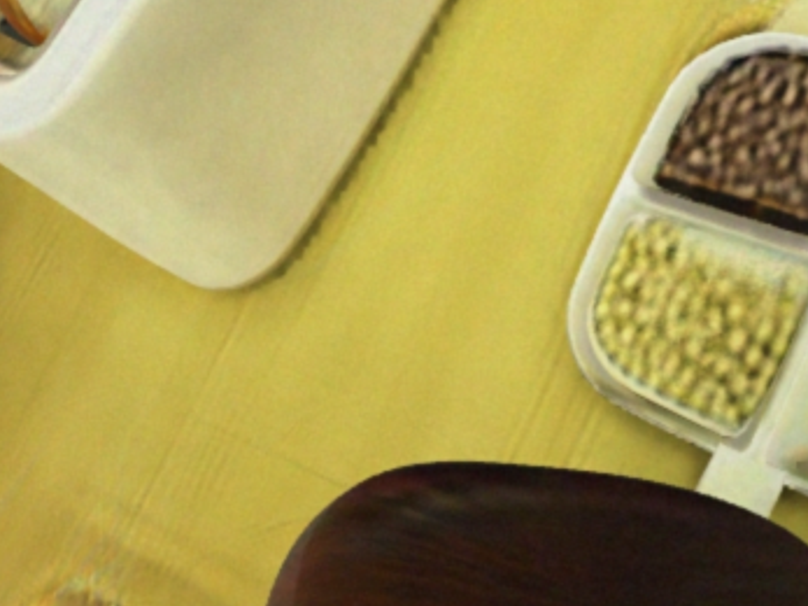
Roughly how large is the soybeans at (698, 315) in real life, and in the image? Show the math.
Actual size ~ 6.7 cm
Edges: (603, 268), (783, 358)
Size in the image = sqrt((783 - 603)**2 + (358 - 268)**2) = 201 px
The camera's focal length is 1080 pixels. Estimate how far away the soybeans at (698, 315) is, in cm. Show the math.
Distance from the camera = focal length * actual size / size in the image = 1080 * 6.7 / 201 = 36.0 cm
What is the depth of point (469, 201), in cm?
44.4
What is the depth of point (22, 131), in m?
0.344
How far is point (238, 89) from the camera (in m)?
0.393
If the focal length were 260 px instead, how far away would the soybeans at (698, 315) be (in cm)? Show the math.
Distance from the camera = focal length * actual size / size in the image = 260 * 6.7 / 201 = 8.7 cm
